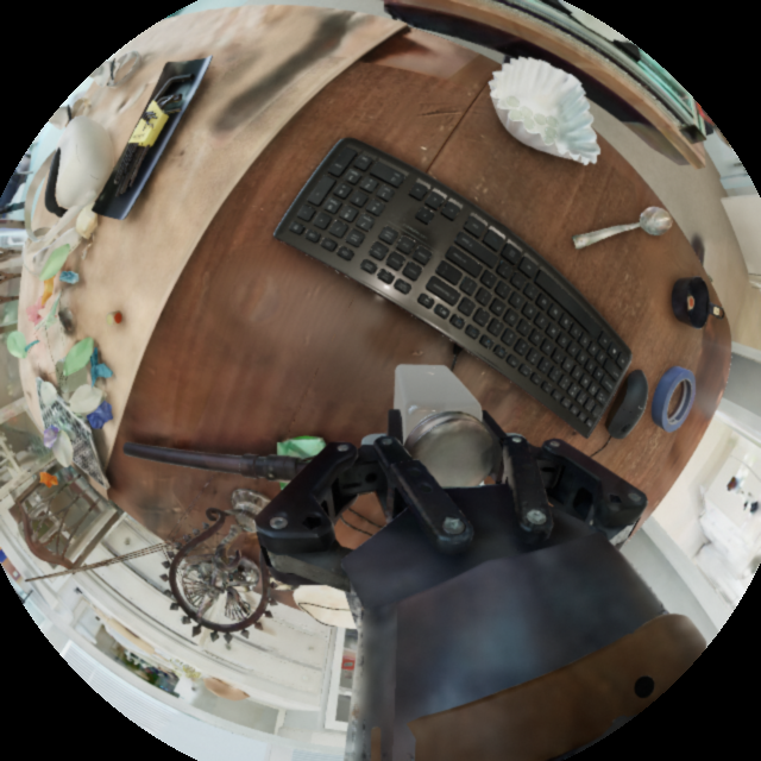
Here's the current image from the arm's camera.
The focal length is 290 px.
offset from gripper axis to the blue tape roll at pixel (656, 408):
Right: 0.403 metres, down: 0.059 metres.
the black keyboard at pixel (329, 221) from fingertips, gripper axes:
Left: 0.086 metres, up: 0.149 metres, forward: 0.130 metres.
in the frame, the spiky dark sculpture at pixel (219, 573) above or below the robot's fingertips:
Below.
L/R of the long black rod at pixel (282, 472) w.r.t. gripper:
Left.
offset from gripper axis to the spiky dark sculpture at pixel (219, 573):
Left: 0.218 metres, down: 0.208 metres.
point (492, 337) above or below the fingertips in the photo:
Above.
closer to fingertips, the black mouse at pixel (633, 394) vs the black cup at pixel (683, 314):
The black mouse.
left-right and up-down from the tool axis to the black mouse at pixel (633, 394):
Right: 0.314 metres, down: 0.030 metres.
